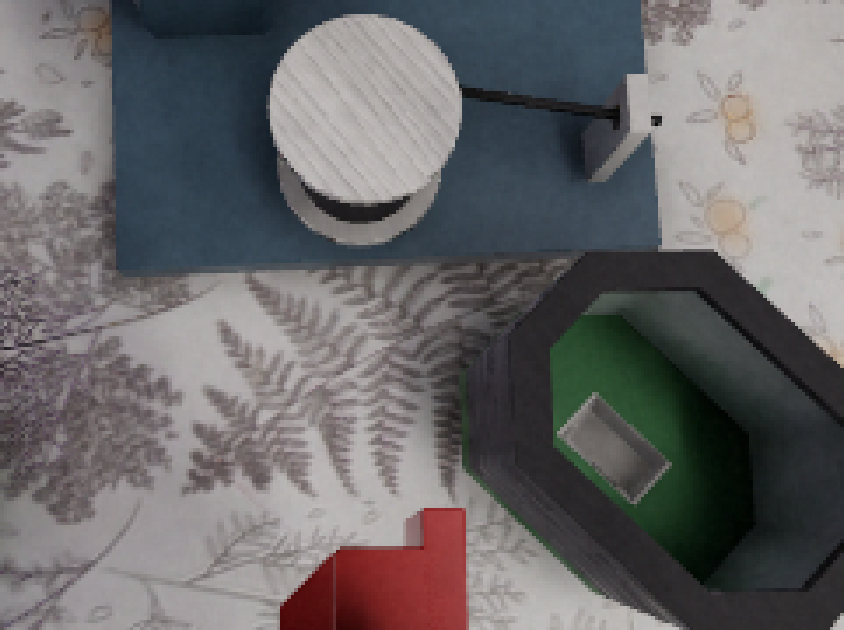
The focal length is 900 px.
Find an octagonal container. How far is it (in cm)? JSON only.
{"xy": [709, 512], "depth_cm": 26.5}
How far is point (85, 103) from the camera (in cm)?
28.8
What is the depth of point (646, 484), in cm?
26.5
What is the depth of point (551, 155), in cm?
27.8
